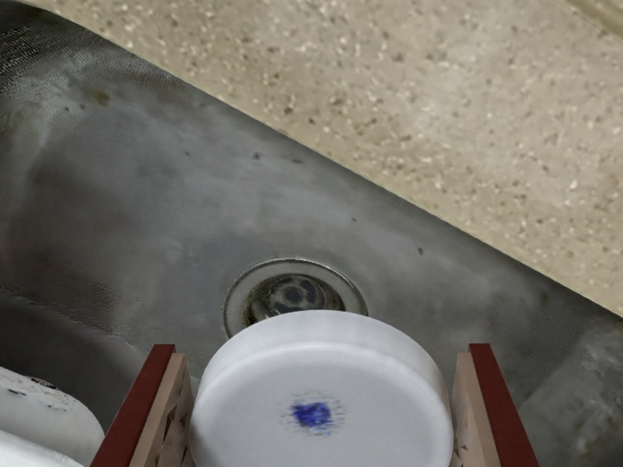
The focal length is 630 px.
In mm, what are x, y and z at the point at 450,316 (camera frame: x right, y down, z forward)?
(90, 54, 404)

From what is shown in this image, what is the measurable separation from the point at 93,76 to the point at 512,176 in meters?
0.225

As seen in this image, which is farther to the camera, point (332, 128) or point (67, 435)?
point (67, 435)

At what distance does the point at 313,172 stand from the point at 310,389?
0.885 ft

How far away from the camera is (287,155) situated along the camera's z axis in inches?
14.00

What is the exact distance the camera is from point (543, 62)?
0.218 m

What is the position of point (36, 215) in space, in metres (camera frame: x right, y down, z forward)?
(-0.162, -0.010, 0.383)

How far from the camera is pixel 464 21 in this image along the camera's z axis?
0.700 feet

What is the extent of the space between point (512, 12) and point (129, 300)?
297 millimetres

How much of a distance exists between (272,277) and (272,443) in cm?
32.5

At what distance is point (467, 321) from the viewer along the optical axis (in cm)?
40.5

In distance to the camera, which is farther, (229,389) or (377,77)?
(377,77)

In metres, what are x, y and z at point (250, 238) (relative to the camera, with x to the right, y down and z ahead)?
(-0.037, 0.003, 0.387)

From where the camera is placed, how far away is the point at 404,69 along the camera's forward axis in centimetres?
22.2

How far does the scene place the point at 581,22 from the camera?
0.211 metres

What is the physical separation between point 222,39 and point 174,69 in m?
0.021

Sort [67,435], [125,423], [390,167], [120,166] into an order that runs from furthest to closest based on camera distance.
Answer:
1. [120,166]
2. [67,435]
3. [390,167]
4. [125,423]

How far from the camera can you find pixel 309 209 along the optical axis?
37.3cm

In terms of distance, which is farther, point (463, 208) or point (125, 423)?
point (463, 208)

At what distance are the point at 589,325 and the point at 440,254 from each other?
112mm

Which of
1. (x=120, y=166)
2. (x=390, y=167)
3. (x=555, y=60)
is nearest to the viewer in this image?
(x=555, y=60)

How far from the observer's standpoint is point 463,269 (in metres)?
0.384

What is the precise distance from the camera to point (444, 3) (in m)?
0.211
